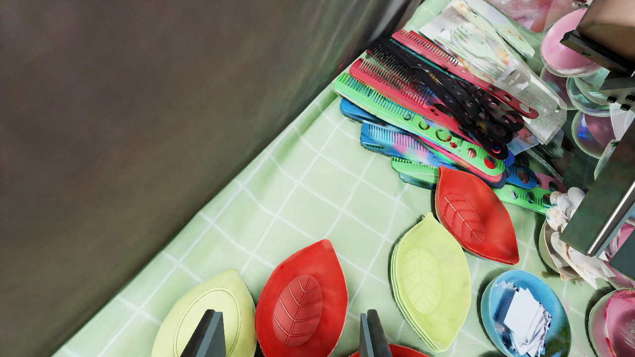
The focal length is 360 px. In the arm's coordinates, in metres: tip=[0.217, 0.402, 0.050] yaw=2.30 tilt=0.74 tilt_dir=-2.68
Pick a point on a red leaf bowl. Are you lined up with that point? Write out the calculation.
Red leaf bowl: at (291, 327)
Where the gripper would land if lowered straight down: (260, 335)
Offset right in the image ~ 0.028 m
Offset up in the image ~ 0.006 m
Image right, in the arm's axes = (cos(yaw), sin(yaw)) = (cos(2.30), sin(2.30)) = (-0.666, 0.746)
Image up, in the arm's axes = (-sin(yaw), cos(yaw)) = (-0.746, -0.666)
Move = offset right * image right + offset up * image up = 0.028 * (-0.666, 0.746) + 0.006 * (-0.746, -0.666) = (-0.023, 0.017) m
New position = tip + move = (0.217, 0.402) + (-0.023, 0.017) = (0.194, 0.419) m
Distance to move = sqrt((-0.023)**2 + 0.017**2) = 0.029 m
Lined up (within 0.02 m)? 0.029 >= 0.02, so no
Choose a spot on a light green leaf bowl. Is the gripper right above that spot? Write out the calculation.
Light green leaf bowl: at (418, 275)
Where the gripper would land if lowered straight down: (260, 335)
Offset right in the image ~ 0.144 m
Offset up in the image ~ 0.051 m
Image right, in the arm's axes = (cos(yaw), sin(yaw)) = (cos(2.30), sin(2.30)) = (-0.666, 0.746)
Image up, in the arm's axes = (-sin(yaw), cos(yaw)) = (-0.746, -0.666)
Move = offset right * image right + offset up * image up = 0.144 * (-0.666, 0.746) + 0.051 * (-0.746, -0.666) = (-0.134, 0.073) m
New position = tip + move = (0.217, 0.402) + (-0.134, 0.073) = (0.083, 0.475) m
Distance to move = sqrt((-0.134)**2 + 0.073**2) = 0.153 m
Lined up (within 0.02 m)? 0.153 >= 0.02, so no
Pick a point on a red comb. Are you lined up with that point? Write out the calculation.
Red comb: at (449, 124)
Where the gripper would land if lowered straight down: (260, 335)
Offset right in the image ~ 0.200 m
Offset up in the image ~ 0.218 m
Image right, in the arm's axes = (cos(yaw), sin(yaw)) = (cos(2.30), sin(2.30)) = (-0.666, 0.746)
Image up, in the arm's axes = (-sin(yaw), cos(yaw)) = (-0.746, -0.666)
Move = offset right * image right + offset up * image up = 0.200 * (-0.666, 0.746) + 0.218 * (-0.746, -0.666) = (-0.296, 0.004) m
New position = tip + move = (0.217, 0.402) + (-0.296, 0.004) = (-0.079, 0.406) m
Distance to move = sqrt((-0.296)**2 + 0.004**2) = 0.296 m
Lined up (within 0.02 m)? 0.296 >= 0.02, so no
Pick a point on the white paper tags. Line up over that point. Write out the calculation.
White paper tags: at (528, 336)
Where the gripper would land if lowered straight down: (260, 335)
Offset right in the image ~ 0.234 m
Offset up in the image ~ -0.001 m
Image right, in the arm's axes = (cos(yaw), sin(yaw)) = (cos(2.30), sin(2.30)) = (-0.666, 0.746)
Image up, in the arm's axes = (-sin(yaw), cos(yaw)) = (-0.746, -0.666)
Move = offset right * image right + offset up * image up = 0.234 * (-0.666, 0.746) + (-0.001) * (-0.746, -0.666) = (-0.155, 0.175) m
New position = tip + move = (0.217, 0.402) + (-0.155, 0.175) = (0.062, 0.577) m
Distance to move = sqrt((-0.155)**2 + 0.175**2) = 0.234 m
Lined up to begin with (within 0.02 m)? 0.234 >= 0.02, so no
